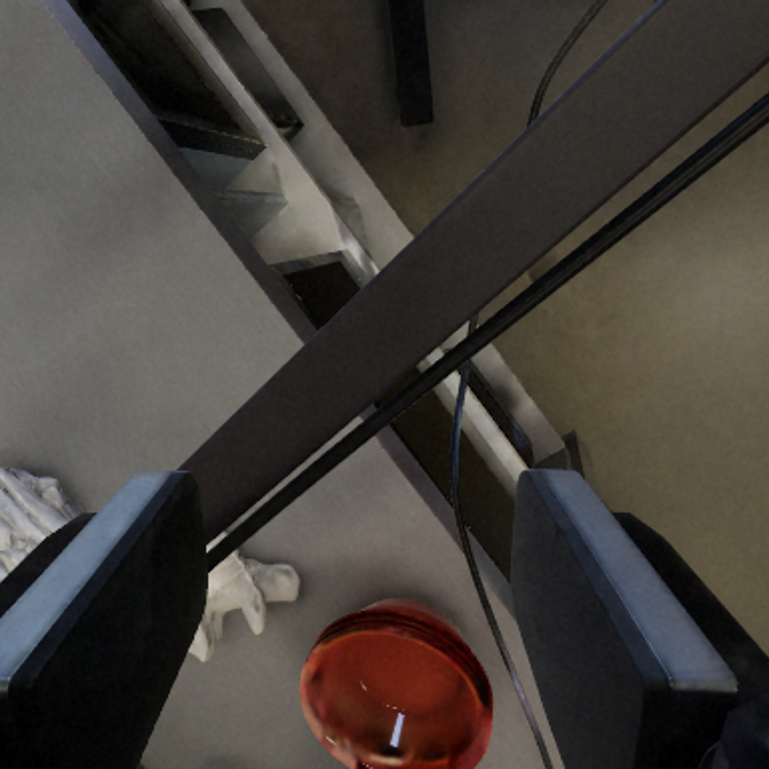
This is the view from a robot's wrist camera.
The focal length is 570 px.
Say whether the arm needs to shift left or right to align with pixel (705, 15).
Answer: Right
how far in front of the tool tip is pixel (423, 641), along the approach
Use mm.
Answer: 283 millimeters
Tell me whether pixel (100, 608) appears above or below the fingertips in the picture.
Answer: Below
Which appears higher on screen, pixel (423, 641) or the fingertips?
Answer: The fingertips
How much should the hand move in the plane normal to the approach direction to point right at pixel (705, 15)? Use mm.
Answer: 58 millimeters to the right and 74 millimeters up
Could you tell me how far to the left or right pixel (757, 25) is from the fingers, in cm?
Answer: 6.6 centimeters to the right
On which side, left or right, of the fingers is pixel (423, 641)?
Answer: Right
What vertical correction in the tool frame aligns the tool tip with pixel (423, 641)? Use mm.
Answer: 269 millimeters down
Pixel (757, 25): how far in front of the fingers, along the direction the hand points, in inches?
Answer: 1.6 inches
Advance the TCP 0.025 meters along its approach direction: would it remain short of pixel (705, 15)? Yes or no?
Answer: Yes
